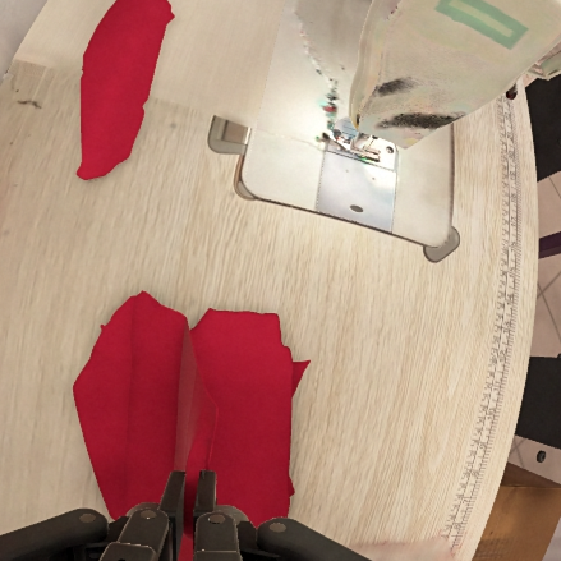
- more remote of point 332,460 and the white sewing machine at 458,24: point 332,460
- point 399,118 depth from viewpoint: 8.6 in
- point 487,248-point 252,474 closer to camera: point 252,474
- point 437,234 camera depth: 12.1 in
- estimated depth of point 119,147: 10.8 in
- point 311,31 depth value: 12.8 in
